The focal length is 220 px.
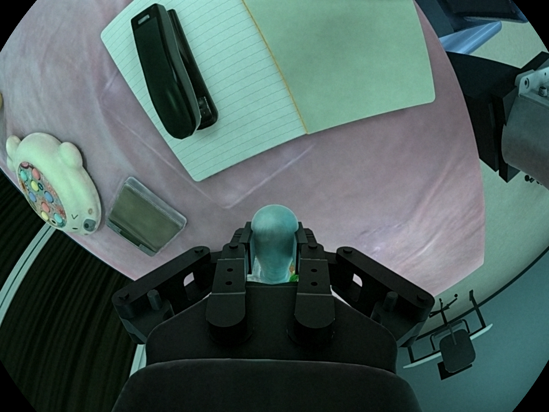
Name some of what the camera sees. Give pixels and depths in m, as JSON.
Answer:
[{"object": "black desk stapler", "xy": [173, 74], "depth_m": 0.119}, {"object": "white whack toy", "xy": [79, 209], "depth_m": 0.247}, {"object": "flat rectangular slab", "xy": [138, 217], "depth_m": 0.280}, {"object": "turquoise toy hammer", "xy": [269, 222], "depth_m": 0.131}]

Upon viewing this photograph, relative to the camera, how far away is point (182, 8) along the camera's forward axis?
4.67 inches

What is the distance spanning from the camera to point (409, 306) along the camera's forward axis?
0.216ft

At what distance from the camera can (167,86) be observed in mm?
123

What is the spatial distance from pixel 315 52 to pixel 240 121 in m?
0.093

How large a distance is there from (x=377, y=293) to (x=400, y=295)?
0.043 feet

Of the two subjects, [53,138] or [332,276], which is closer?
[332,276]

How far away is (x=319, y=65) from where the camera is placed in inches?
5.99

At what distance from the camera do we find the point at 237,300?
6.3cm

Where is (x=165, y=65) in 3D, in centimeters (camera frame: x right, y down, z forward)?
(-7.6, -9.8, 11.5)

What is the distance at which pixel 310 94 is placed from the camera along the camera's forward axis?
0.170 m

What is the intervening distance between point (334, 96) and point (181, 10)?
15.8cm

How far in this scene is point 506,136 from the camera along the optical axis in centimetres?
17.0

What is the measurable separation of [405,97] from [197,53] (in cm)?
19.0

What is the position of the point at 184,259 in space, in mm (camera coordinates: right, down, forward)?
(-45, 27, 99)

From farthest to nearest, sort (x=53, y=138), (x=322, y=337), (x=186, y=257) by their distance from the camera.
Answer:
1. (x=53, y=138)
2. (x=186, y=257)
3. (x=322, y=337)

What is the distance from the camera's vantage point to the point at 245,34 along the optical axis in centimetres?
14.0

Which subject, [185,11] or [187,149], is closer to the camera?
[185,11]
